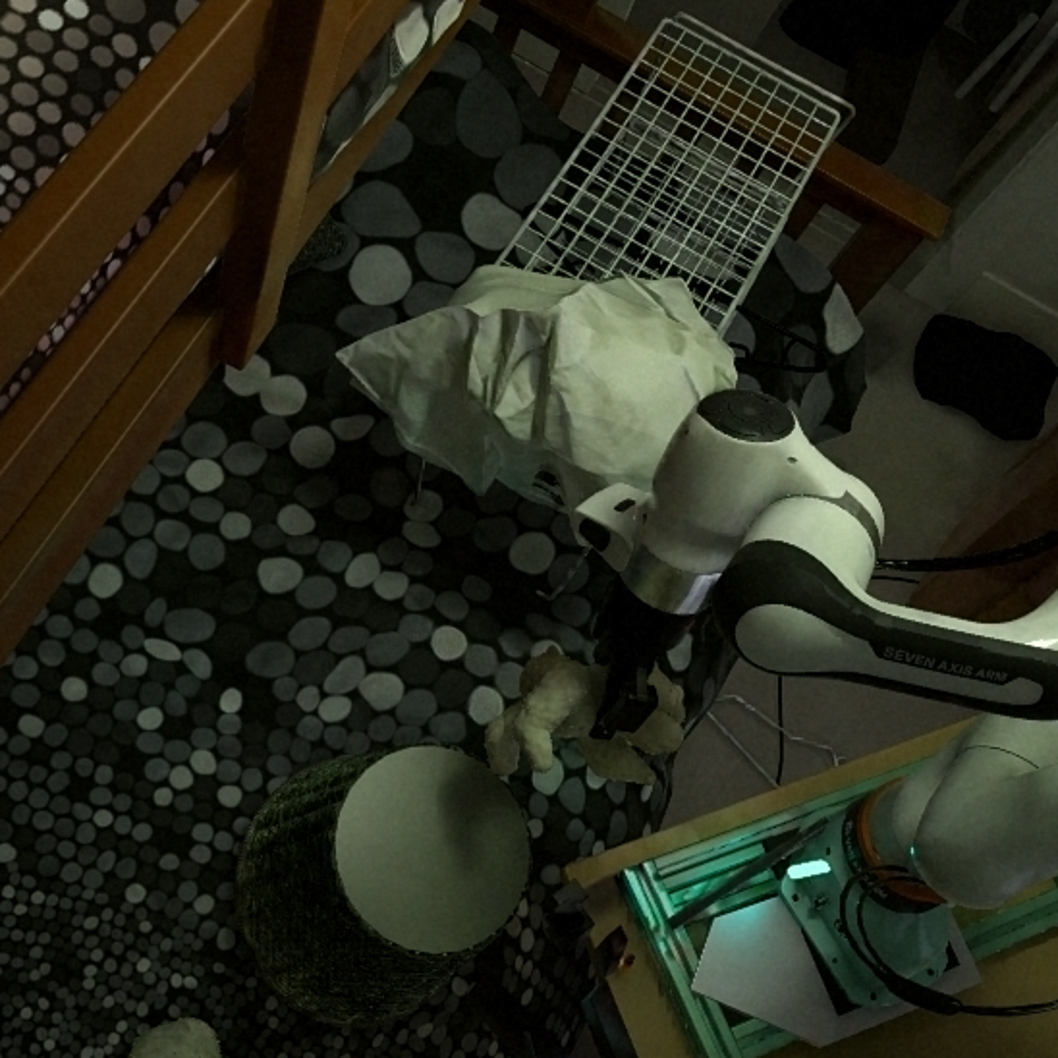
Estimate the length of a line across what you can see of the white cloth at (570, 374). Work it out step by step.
True size ≈ 33.6 cm
Edges: (427, 461), (692, 302)
Size in the image = √((692 - 427)² + (461 - 302)²) = 309 px
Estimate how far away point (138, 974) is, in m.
1.45
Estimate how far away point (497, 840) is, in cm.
134.1
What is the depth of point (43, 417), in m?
0.74
